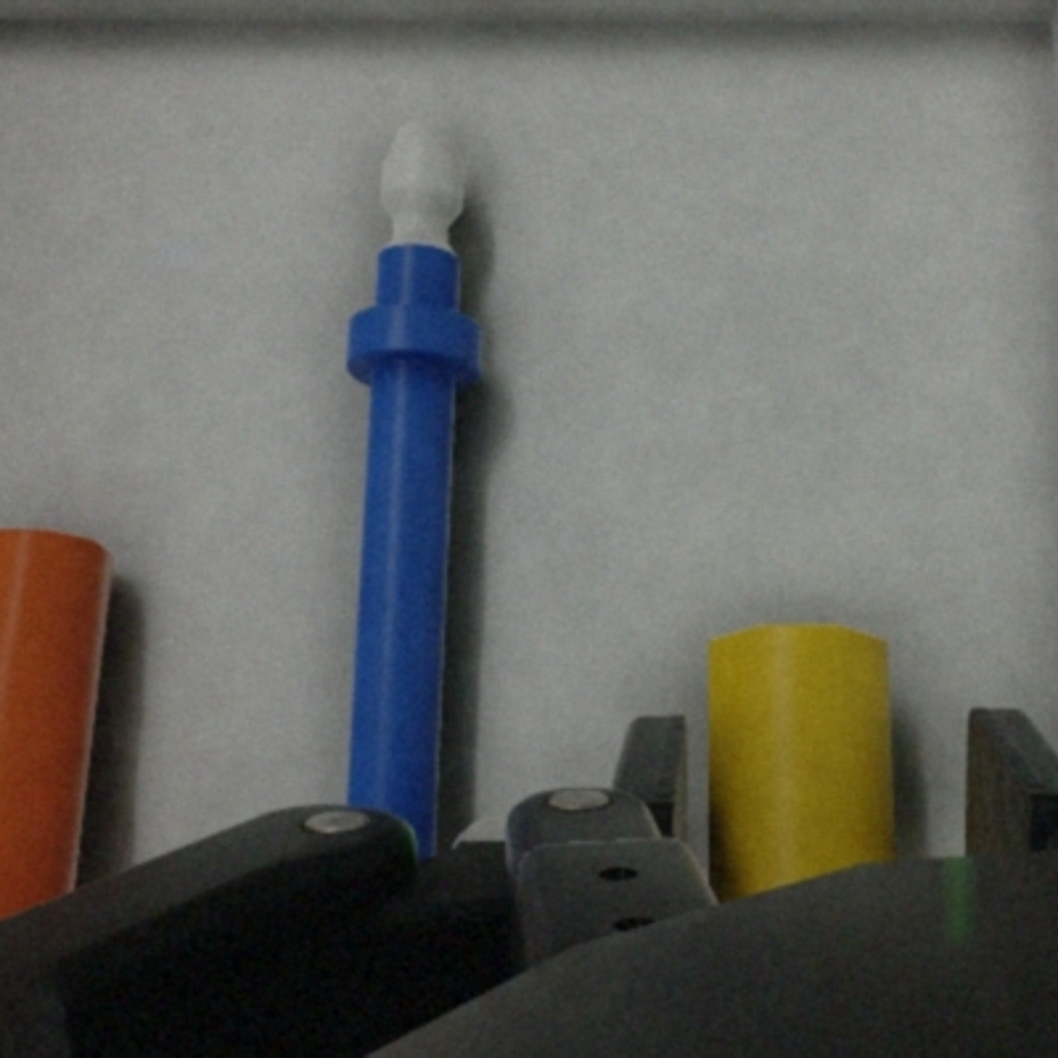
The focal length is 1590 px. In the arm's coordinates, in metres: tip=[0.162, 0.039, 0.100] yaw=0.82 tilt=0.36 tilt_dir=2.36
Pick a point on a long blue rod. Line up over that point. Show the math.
Long blue rod: at (392, 636)
Where the gripper would land: (823, 808)
Error right in the picture ≈ -0.048 m
Error up in the picture ≈ 0.019 m
Picture right, in the arm's axes = (cos(yaw), sin(yaw)) = (cos(0.82), sin(0.82)) = (0.682, 0.731)
Picture up, in the arm's axes = (-sin(yaw), cos(yaw)) = (-0.731, 0.682)
Move = error right × picture right + error up × picture up = -0.048 × (0.682, 0.731) + 0.019 × (-0.731, 0.682) = (-0.047, -0.022) m
New position = tip + move = (0.162, 0.039) + (-0.047, -0.022) = (0.115, 0.017) m
Distance to move = √((-0.047)² + (-0.022)²) = 0.052 m
Already lined up (within 0.02 m)? 0.052 ≥ 0.02, so no
